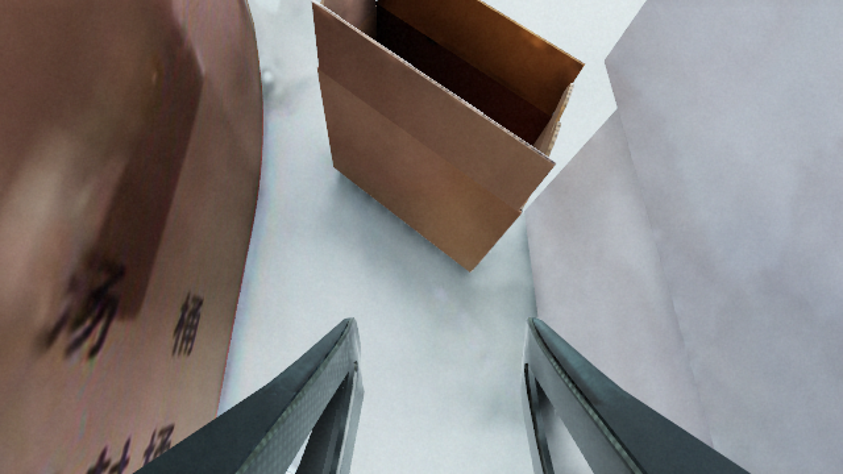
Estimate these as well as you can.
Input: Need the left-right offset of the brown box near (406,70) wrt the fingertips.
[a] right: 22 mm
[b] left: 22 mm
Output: b
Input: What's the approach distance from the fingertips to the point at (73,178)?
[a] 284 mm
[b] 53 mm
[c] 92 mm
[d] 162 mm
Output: b
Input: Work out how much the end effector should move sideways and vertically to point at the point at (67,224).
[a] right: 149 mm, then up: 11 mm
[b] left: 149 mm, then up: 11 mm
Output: b
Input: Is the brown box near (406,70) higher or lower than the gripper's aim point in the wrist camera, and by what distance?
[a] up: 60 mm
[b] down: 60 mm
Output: a
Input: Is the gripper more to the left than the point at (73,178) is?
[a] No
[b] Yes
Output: a
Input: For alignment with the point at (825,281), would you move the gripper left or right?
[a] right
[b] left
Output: a
